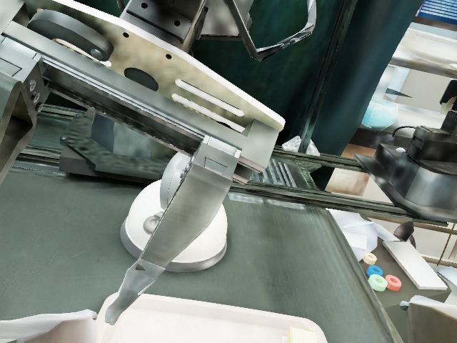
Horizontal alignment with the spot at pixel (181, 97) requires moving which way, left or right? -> left
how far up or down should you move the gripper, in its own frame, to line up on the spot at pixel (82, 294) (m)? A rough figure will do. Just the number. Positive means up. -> -0.14
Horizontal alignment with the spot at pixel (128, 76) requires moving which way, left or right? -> left
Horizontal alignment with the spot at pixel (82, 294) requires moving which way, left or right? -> left
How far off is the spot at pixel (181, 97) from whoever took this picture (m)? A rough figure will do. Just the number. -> 0.22
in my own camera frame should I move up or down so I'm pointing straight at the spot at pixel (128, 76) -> up
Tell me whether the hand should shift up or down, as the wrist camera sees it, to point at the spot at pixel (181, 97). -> up
